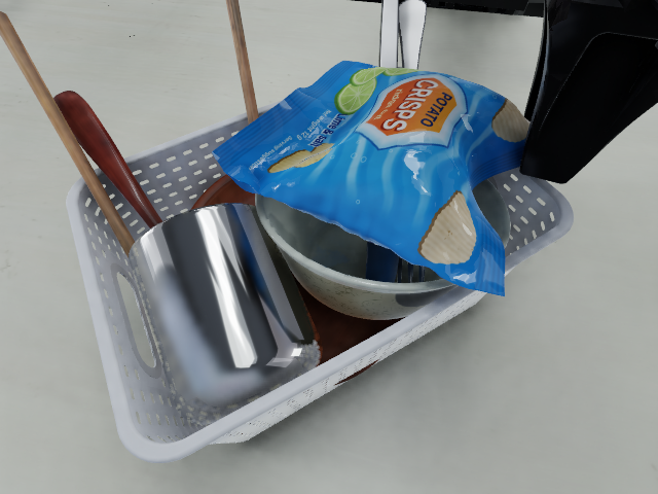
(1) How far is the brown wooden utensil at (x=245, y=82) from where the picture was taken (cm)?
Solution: 20.5 cm.
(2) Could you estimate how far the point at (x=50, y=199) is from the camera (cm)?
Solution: 29.4 cm.
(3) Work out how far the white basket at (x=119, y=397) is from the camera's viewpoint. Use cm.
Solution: 12.9 cm.
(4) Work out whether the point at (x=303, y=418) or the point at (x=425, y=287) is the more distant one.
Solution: The point at (x=303, y=418).
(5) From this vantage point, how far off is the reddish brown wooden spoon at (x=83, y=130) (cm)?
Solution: 18.4 cm.
